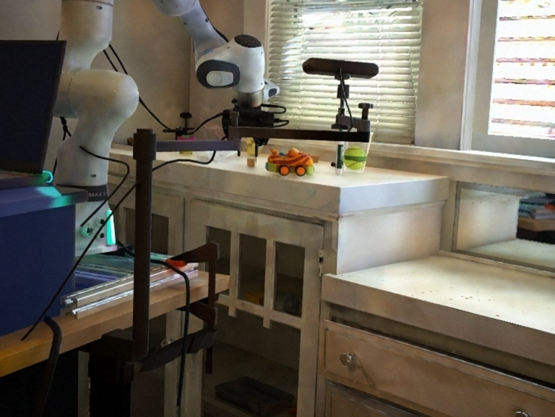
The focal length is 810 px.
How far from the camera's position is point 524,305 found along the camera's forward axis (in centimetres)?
175.0

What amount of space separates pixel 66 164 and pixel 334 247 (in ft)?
2.148

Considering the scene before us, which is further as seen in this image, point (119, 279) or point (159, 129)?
point (159, 129)

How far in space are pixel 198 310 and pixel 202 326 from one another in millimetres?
620

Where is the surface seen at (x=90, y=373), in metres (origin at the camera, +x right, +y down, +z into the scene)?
(-0.448, 0.396, 1.947)

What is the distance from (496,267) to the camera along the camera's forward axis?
6.960 feet

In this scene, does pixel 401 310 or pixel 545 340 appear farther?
pixel 401 310

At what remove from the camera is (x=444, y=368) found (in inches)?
67.39

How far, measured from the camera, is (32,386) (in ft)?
5.043

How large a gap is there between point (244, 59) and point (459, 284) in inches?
30.08

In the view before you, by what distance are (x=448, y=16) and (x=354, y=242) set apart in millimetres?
681

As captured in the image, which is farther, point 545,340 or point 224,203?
point 224,203

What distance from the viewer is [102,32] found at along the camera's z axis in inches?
68.34

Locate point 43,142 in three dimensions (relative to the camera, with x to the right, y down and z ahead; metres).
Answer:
(-0.424, -0.119, 1.473)

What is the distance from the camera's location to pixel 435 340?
1.767 metres

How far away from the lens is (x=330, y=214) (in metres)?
1.936

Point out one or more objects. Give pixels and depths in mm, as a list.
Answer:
- orange toy car (290, 164): 2084 mm

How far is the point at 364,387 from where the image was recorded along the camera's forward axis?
1.877 meters
